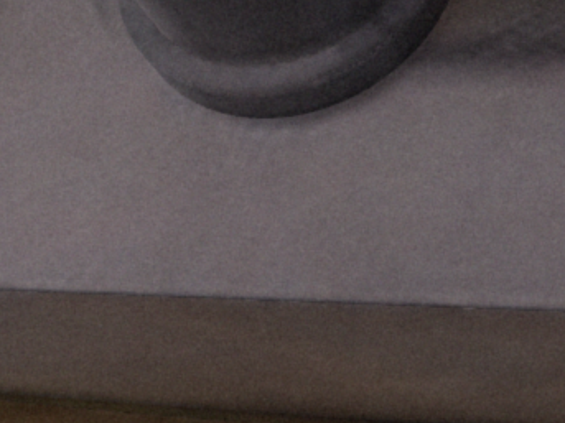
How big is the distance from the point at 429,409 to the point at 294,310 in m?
0.073

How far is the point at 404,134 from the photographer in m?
0.134

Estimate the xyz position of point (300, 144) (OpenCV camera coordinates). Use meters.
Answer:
(0.002, -0.009, 0.138)

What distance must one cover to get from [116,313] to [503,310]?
60mm

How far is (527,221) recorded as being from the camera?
0.123 meters

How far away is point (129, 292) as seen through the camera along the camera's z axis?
140mm

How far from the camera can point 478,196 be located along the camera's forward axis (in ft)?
0.416

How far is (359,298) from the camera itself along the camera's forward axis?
0.127m

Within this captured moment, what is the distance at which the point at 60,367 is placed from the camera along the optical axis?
210 mm

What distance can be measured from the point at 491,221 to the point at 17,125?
75 millimetres

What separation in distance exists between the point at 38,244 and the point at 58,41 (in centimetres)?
3.3

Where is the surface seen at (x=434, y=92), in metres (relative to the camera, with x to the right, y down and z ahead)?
(0.020, -0.016, 0.134)

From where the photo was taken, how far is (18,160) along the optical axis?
0.506 ft

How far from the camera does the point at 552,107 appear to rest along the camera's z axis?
0.419ft

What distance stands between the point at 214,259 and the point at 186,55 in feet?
0.094

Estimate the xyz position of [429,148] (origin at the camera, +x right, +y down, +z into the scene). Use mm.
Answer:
(19, -8, 131)

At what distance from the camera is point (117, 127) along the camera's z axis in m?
0.150
